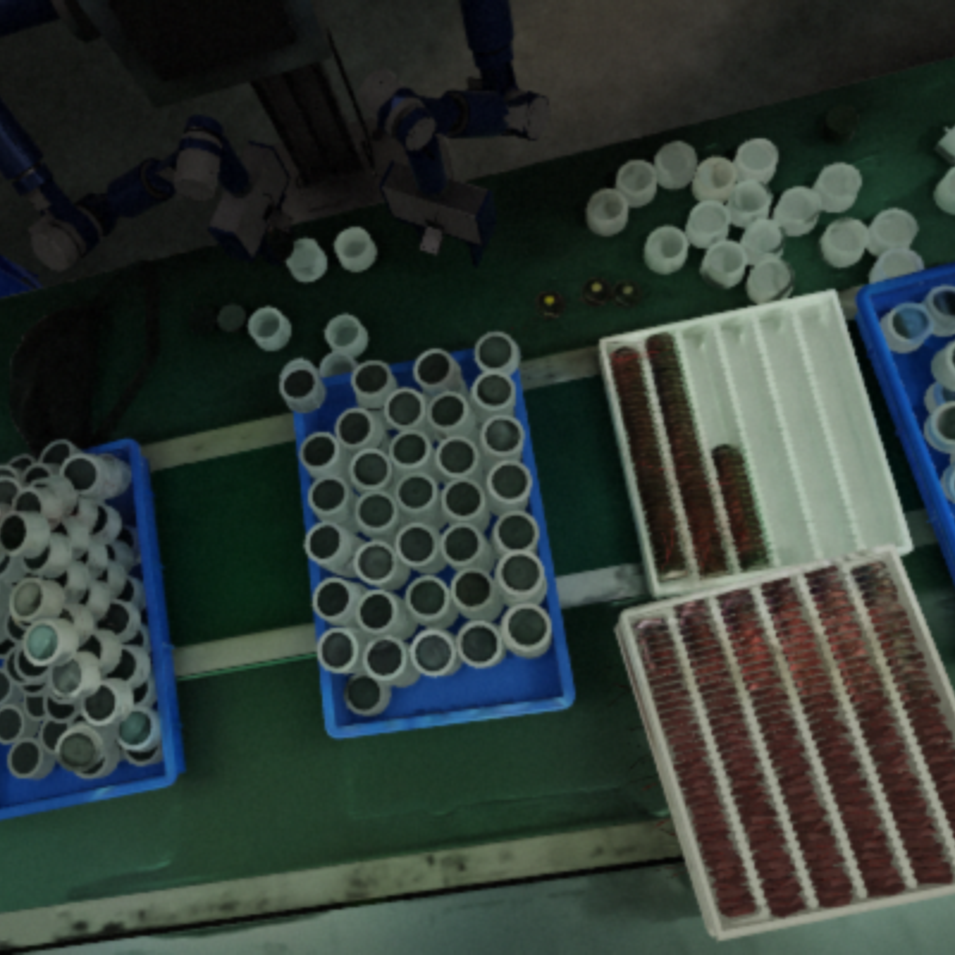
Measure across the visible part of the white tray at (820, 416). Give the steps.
Physical span ≈ 35.6 cm
Edges: (623, 474), (874, 420)
Span in the image = √((874 − 623)² + (474 − 420)²) = 257 px
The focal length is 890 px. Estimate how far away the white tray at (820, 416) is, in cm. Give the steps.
Depth = focal length × physical span ÷ span in the image = 890 × 35.6 ÷ 257 = 123.3 cm
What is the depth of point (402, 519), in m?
1.34
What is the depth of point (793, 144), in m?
1.44
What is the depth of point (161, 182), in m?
1.24
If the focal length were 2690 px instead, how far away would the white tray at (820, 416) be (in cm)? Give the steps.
Depth = focal length × physical span ÷ span in the image = 2690 × 35.6 ÷ 257 = 372.6 cm
